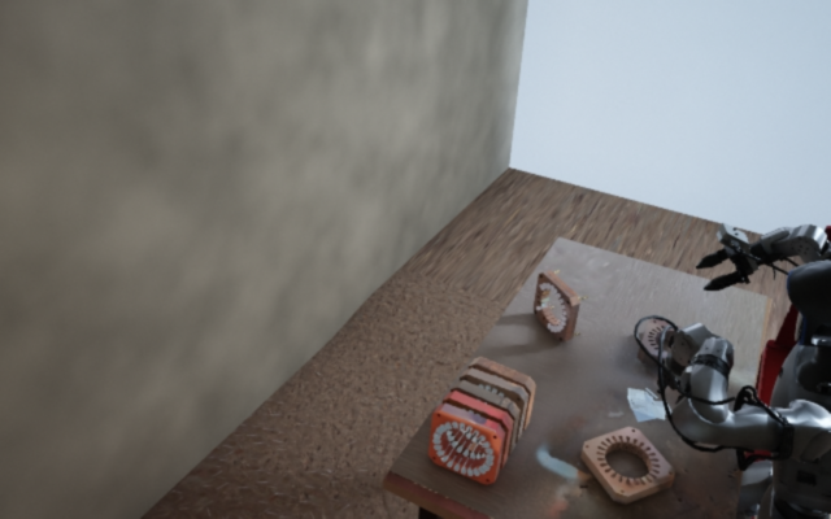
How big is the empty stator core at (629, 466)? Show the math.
Actual span ≈ 13.0 cm
Opposite edges: (605, 434), (650, 494)
Span in the image = √((650 - 605)² + (494 - 434)²) = 75 px
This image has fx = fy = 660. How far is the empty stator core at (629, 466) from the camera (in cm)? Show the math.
Distance = focal length × actual span / span in the image = 660 × 13.0 / 75 = 114.4 cm
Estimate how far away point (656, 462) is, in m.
1.196
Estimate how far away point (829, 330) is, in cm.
109.1
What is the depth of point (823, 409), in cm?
103.2
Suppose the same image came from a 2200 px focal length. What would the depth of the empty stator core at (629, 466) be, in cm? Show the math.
Distance = focal length × actual span / span in the image = 2200 × 13.0 / 75 = 381.3 cm
